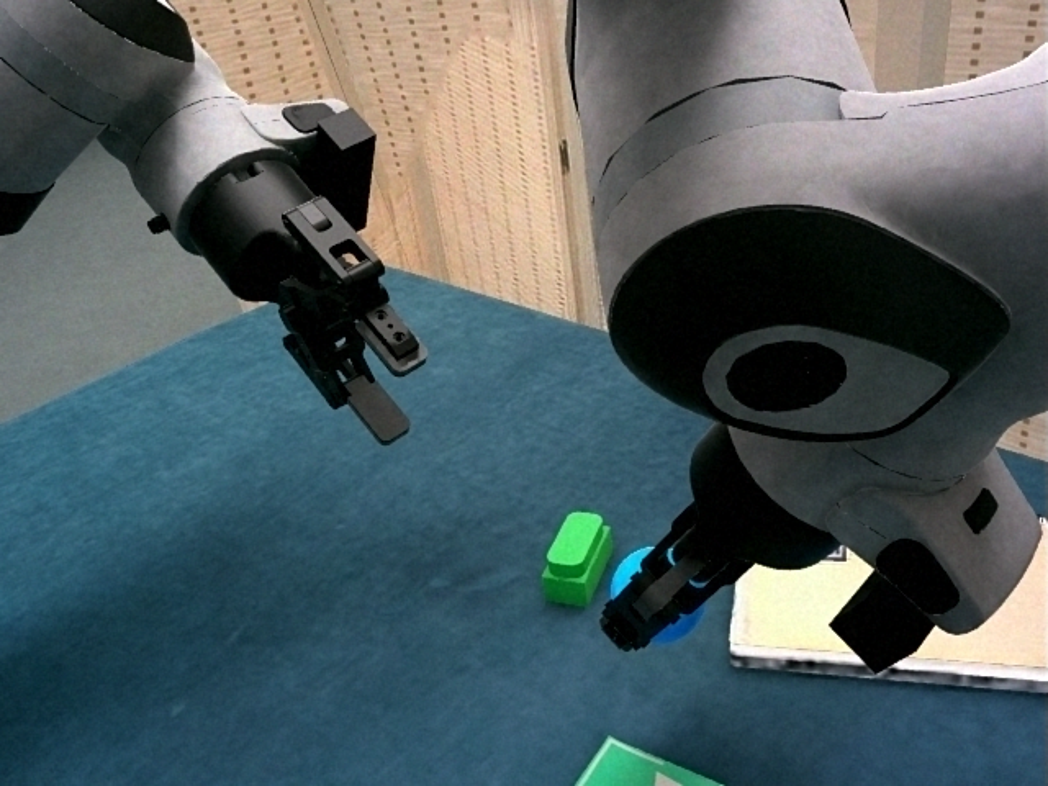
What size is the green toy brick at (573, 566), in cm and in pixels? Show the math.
Actual size ~ 7.1 cm
Edge pixels: (557, 602), (597, 514)
Apparent size = sqrt((597 - 557)**2 + (602 - 514)**2) = 97 px
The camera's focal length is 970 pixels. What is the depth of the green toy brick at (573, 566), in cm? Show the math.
Depth = focal length * actual size / apparent size = 970 * 7.1 / 97 = 71.0 cm
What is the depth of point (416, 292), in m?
1.210
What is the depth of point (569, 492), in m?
0.805
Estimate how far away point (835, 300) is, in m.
0.246
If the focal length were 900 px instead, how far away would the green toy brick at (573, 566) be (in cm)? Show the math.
Depth = focal length * actual size / apparent size = 900 * 7.1 / 97 = 65.9 cm
